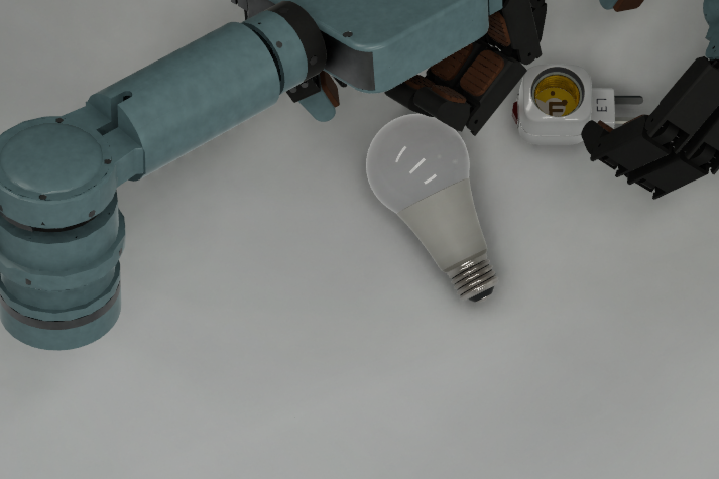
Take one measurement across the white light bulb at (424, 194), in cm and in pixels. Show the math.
Physical size ≈ 9.5 cm
Endpoints: (405, 115), (443, 272)
Size in pixels = √((443 - 405)² + (272 - 115)²) = 162 px
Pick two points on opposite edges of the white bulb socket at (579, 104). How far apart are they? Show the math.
Physical size ≈ 7.7 cm
Endpoints: (513, 104), (639, 104)
Size in pixels = 639 - 513 = 126 px
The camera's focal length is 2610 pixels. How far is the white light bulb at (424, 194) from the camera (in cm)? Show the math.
Distance from the camera = focal length · physical size / size in pixels = 2610 · 9.5 / 162 = 153.1 cm
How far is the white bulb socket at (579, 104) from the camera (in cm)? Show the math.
Distance from the camera = focal length · physical size / size in pixels = 2610 · 7.7 / 126 = 159.5 cm
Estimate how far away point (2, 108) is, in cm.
159.0
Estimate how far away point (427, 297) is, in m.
1.548
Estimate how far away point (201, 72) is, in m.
1.292
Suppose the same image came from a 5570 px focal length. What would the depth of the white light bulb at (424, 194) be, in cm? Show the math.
Distance from the camera = focal length · physical size / size in pixels = 5570 · 9.5 / 162 = 326.6 cm
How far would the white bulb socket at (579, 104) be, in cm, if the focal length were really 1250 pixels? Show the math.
Distance from the camera = focal length · physical size / size in pixels = 1250 · 7.7 / 126 = 76.4 cm
